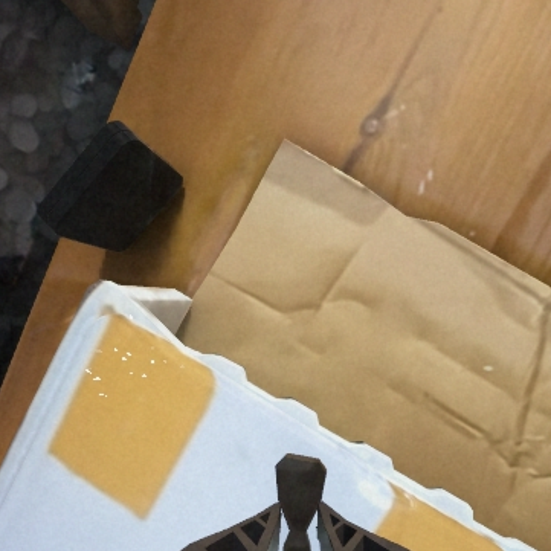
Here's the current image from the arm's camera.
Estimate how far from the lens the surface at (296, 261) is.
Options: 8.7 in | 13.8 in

8.7 in

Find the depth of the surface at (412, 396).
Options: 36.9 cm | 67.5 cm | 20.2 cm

20.2 cm

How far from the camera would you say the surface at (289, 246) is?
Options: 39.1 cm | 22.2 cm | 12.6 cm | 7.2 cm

22.2 cm

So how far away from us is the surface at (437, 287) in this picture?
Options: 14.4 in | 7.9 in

7.9 in

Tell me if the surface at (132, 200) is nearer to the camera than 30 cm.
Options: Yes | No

Yes

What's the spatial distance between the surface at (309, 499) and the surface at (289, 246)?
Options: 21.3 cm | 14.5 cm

14.5 cm

